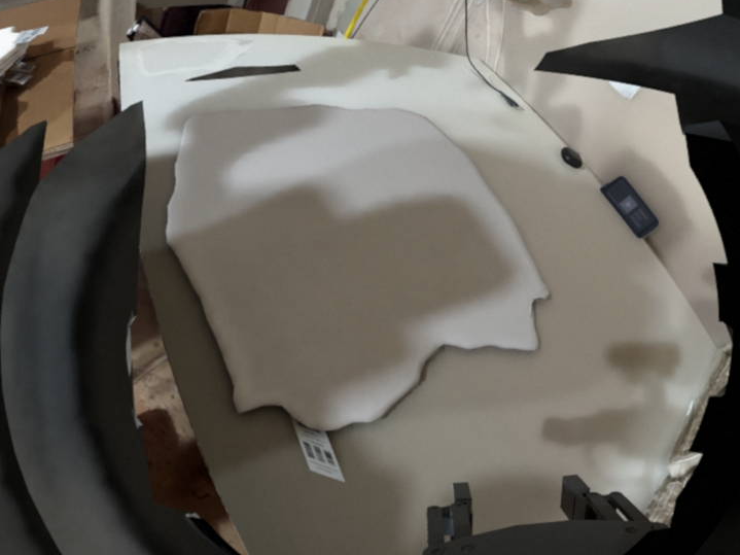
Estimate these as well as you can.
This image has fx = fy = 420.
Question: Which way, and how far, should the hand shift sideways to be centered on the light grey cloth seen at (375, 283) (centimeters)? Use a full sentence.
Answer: Compared with the fingertips, the light grey cloth seen at (375, 283) sits off to the side by 10.2 cm to the left.

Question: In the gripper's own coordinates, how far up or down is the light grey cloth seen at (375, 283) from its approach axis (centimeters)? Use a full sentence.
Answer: In the gripper's frame, the vertical correction needed to align with the light grey cloth seen at (375, 283) is 12.7 cm up.

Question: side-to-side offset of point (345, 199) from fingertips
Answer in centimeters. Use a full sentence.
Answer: The off-center distance of point (345, 199) from the gripper centerline is 14.5 cm to the left.

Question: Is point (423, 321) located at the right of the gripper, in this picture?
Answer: No

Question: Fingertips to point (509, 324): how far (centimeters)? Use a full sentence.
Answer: Right now, point (509, 324) is 31.4 cm from the gripper tips.

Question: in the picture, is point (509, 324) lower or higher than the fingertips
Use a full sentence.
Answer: Point (509, 324) is higher in the picture.

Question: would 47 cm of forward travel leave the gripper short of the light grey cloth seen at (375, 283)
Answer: No

